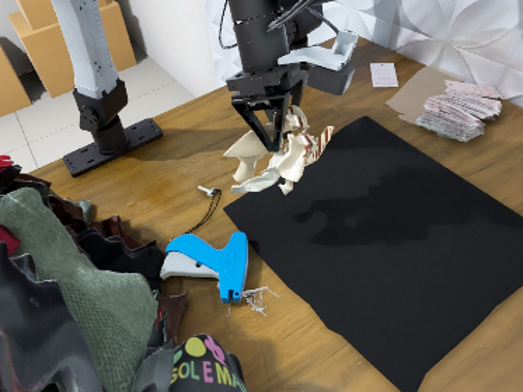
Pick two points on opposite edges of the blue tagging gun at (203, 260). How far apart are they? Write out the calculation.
Physical size ≈ 12.4 cm
Opposite edges: (165, 252), (246, 270)
Size in pixels = sqrt((246 - 165)^2 + (270 - 252)^2) = 83 px
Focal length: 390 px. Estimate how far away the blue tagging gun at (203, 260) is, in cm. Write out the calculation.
Distance from the camera = focal length * physical size / size in pixels = 390 * 12.4 / 83 = 58.3 cm
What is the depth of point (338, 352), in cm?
46.5
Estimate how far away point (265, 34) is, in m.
0.42
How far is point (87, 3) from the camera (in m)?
0.55
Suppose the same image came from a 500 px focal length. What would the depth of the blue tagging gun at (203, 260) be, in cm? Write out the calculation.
Distance from the camera = focal length * physical size / size in pixels = 500 * 12.4 / 83 = 74.7 cm
